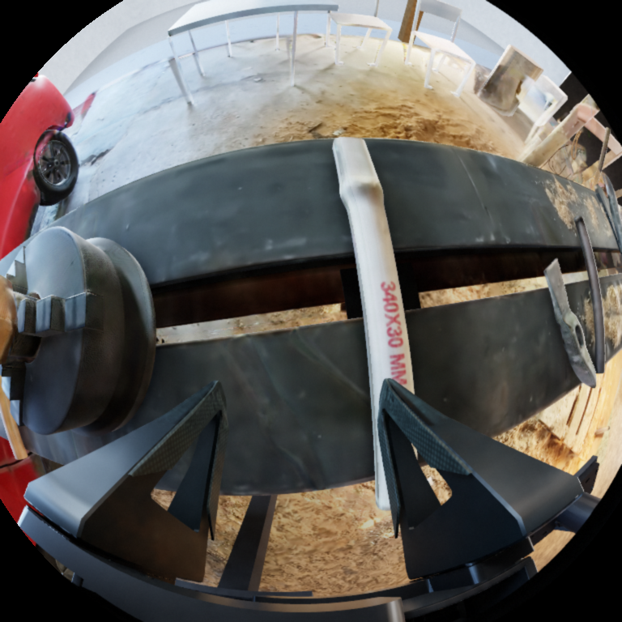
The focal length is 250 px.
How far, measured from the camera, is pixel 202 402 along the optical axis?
0.241 feet

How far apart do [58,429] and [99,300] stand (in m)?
0.107

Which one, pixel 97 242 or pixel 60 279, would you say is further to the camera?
pixel 97 242

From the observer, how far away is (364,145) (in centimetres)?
19.8

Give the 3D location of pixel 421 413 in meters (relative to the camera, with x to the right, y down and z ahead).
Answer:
(0.033, 0.030, 0.065)

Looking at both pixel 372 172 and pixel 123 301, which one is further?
pixel 372 172

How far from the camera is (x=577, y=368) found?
181 mm

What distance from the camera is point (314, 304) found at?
0.430 m

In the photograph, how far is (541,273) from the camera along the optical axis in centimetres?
45.2

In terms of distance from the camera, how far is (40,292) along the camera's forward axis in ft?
0.383

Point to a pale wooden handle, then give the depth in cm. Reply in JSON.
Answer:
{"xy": [379, 252], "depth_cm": 18.1}

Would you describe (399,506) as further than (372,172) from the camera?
No

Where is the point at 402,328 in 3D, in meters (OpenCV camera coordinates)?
(0.066, 0.013, 0.174)

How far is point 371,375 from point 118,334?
19.5 cm

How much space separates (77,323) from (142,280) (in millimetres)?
80

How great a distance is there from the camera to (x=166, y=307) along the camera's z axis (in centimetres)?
42.5

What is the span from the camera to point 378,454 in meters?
0.163

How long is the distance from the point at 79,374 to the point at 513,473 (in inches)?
8.18

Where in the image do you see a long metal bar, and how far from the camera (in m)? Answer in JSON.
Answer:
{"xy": [591, 276], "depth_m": 0.202}
